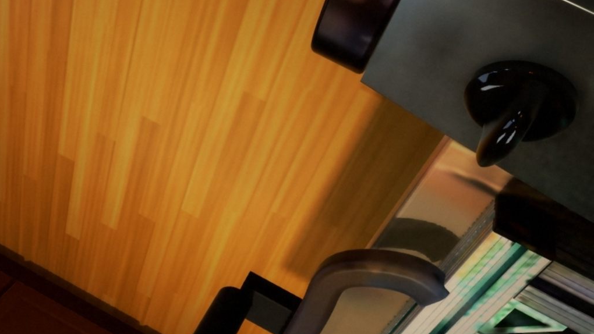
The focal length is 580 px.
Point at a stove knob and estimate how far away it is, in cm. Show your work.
Position in the image: (515, 108)
Edges: (475, 122), (567, 79)
Apparent size = √((567 - 475)² + (122 - 79)²) = 102 px
Physical size ≈ 4.3 cm
Distance = focal length × physical size / apparent size = 580 × 4.3 / 102 = 24.5 cm
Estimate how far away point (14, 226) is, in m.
1.963
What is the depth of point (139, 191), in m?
1.634
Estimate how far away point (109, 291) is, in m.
1.967
